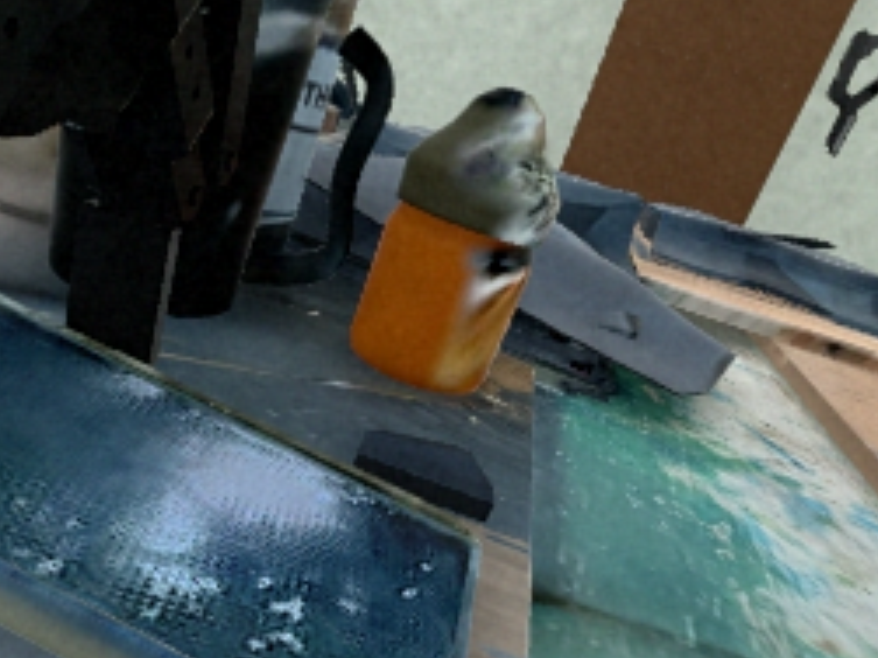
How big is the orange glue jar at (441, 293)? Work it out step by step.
Actual size ~ 5.6 cm
Opposite edges: (411, 384), (464, 228)
Size in the image = sqrt((464 - 411)**2 + (384 - 228)**2) = 165 px
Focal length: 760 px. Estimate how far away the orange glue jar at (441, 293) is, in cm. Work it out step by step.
Depth = focal length * actual size / size in the image = 760 * 5.6 / 165 = 25.8 cm
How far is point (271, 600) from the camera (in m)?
0.12
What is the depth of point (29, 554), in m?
0.11
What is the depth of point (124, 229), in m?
0.17
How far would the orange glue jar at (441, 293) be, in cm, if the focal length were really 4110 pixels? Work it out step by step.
Depth = focal length * actual size / size in the image = 4110 * 5.6 / 165 = 139.5 cm
